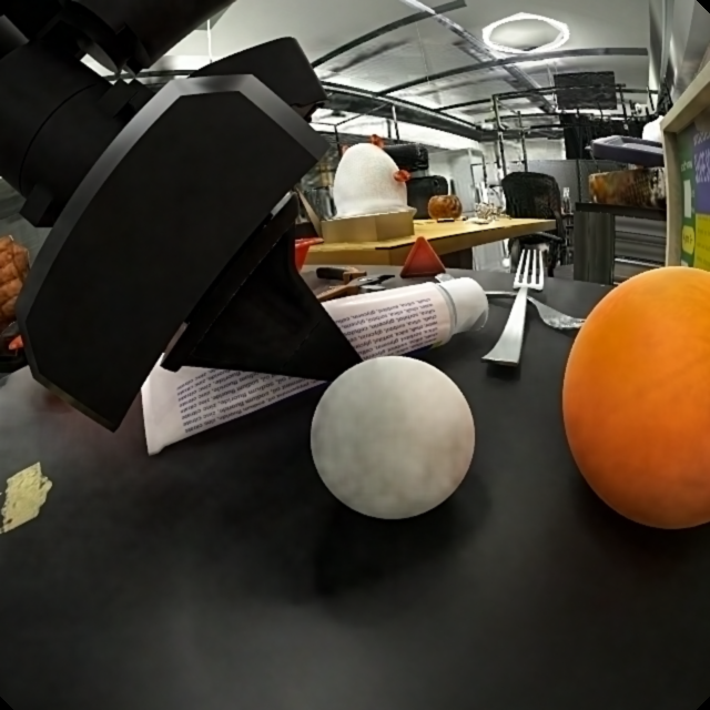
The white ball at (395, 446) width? 1.4 in.
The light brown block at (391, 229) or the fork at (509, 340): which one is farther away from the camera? The light brown block.
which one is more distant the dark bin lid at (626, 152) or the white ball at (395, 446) The dark bin lid.
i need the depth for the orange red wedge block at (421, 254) 13.1 in.
